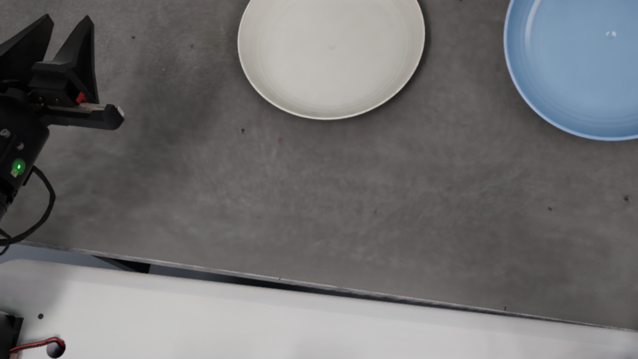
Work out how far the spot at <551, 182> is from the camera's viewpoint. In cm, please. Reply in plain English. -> The depth of the spot at <551, 182> is 60.8 centimeters.
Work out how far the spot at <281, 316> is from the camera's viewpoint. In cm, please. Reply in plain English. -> The depth of the spot at <281, 316> is 59.0 centimeters.
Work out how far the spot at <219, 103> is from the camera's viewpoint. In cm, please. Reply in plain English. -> The depth of the spot at <219, 103> is 67.3 centimeters.
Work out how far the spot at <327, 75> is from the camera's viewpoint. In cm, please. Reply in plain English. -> The depth of the spot at <327, 75> is 66.4 centimeters.
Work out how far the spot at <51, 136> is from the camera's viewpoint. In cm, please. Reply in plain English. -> The depth of the spot at <51, 136> is 68.1 centimeters.
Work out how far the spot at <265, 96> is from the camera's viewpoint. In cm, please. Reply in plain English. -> The depth of the spot at <265, 96> is 63.7 centimeters.
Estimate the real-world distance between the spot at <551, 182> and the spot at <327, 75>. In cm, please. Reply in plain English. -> Taking depth into account, the spot at <551, 182> and the spot at <327, 75> are 25.3 centimeters apart.
